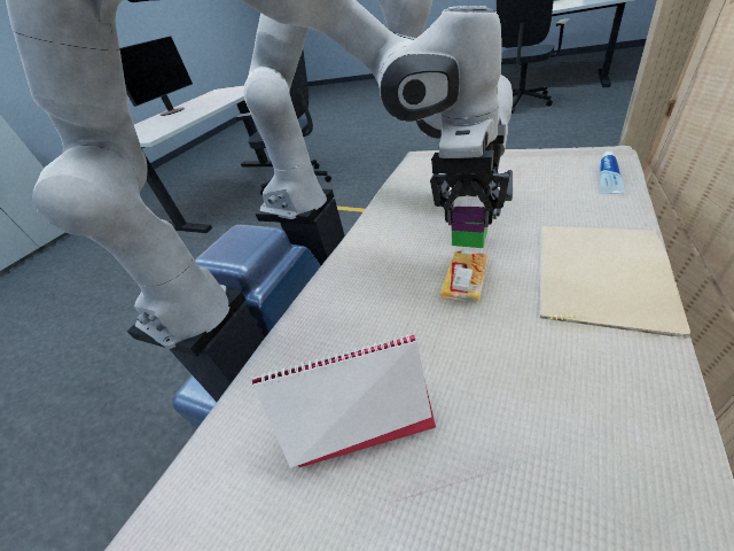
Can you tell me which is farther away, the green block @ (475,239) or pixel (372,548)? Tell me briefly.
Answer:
I'd go with the green block @ (475,239).
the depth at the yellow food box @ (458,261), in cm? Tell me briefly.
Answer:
75.2 cm from the camera.
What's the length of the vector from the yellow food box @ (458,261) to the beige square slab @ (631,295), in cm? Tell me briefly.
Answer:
Roughly 31.5 cm in a straight line.
